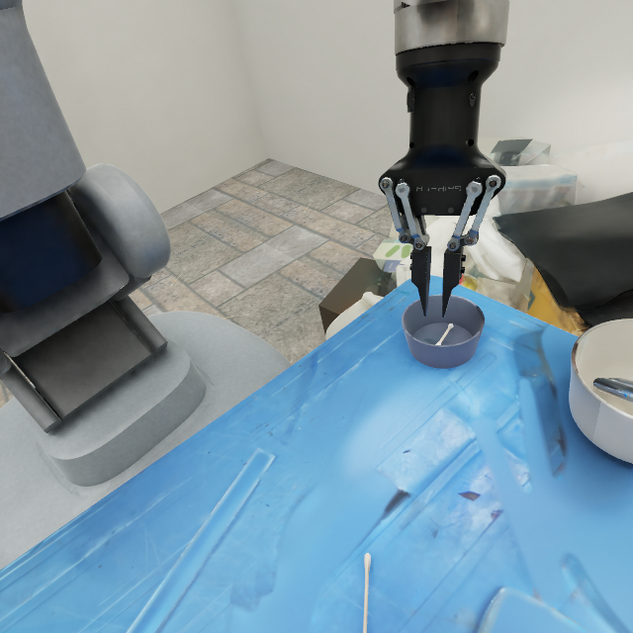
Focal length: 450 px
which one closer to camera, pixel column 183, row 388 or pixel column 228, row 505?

Pixel column 228, row 505.

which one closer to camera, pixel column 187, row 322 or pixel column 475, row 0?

Pixel column 475, row 0.

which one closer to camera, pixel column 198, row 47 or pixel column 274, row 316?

Pixel column 274, row 316.

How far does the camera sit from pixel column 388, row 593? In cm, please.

30.6 cm.

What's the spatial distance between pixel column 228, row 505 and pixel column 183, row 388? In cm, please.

34.6 cm.

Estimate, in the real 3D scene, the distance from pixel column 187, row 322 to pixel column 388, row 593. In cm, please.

71.7 cm.

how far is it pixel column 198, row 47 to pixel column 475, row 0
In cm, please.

199.1 cm.

